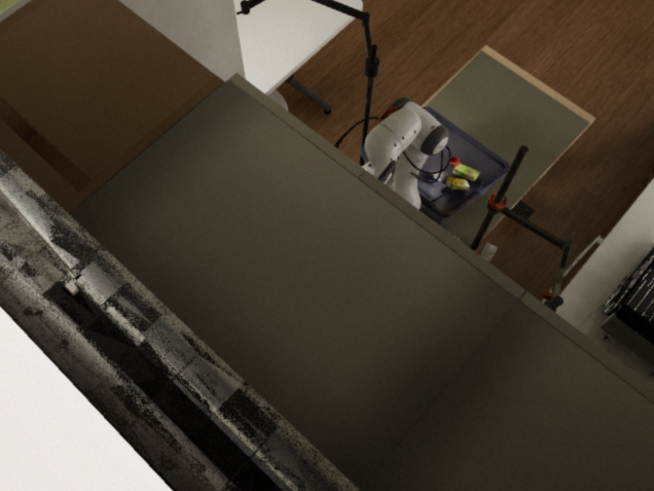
Camera distance of pixel column 243, row 268, in cm? No need to be exact. 97 cm.
Any idea how far pixel column 441, row 415 is from the dark flat panel located at column 510, row 285, in cm? No need to be exact. 21 cm.
Which is at less depth: pixel column 139, row 82 or pixel column 159, row 288? Pixel column 159, row 288.
What's the camera depth reading for the dark flat panel located at column 510, row 285, in cm? No need to be exact. 97 cm.
